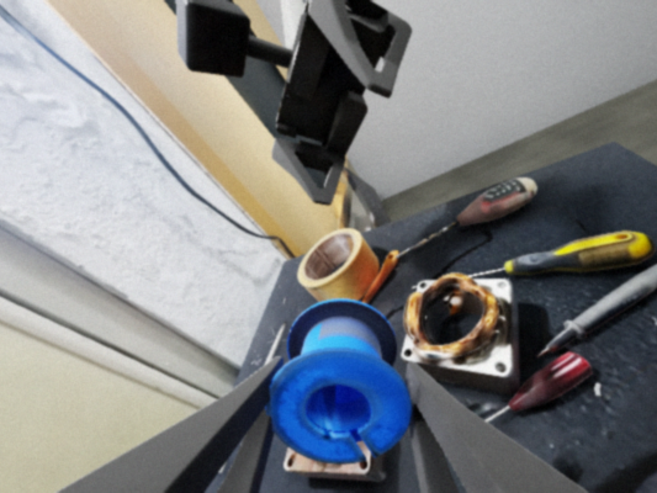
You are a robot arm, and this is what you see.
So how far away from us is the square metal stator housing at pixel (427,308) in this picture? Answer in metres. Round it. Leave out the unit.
0.23

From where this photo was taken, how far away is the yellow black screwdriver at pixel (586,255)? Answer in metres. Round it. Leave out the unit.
0.20

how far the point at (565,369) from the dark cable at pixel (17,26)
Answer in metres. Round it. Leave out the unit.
0.61

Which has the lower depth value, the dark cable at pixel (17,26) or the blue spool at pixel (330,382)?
blue spool

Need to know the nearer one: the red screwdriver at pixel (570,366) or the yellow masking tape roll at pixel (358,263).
red screwdriver

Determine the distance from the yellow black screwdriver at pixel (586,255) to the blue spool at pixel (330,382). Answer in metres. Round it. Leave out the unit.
0.24

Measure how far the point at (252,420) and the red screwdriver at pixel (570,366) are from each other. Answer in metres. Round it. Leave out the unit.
0.20

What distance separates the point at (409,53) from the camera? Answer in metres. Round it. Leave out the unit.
1.34

